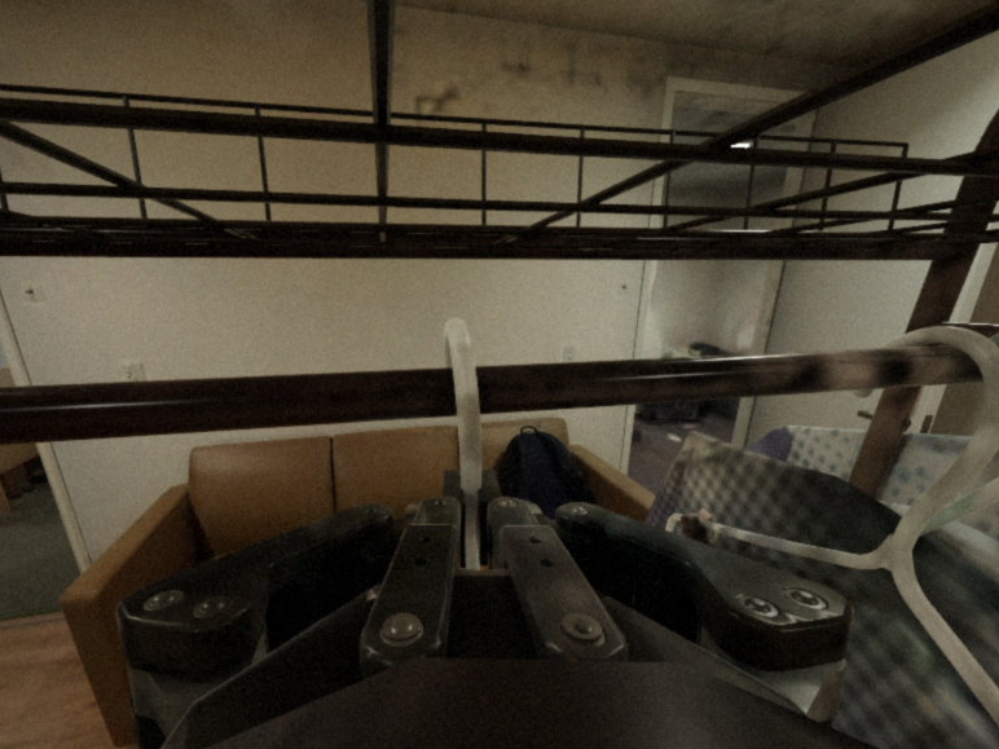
### How far must the jaws travel forward to reach the level of the clothes rack near x=130, y=232?
A) 2.7 centimetres
B) 4.3 centimetres
B

### The clothes rack near x=130, y=232 sits on which side of the fingers, left or right?
A) right
B) left
B

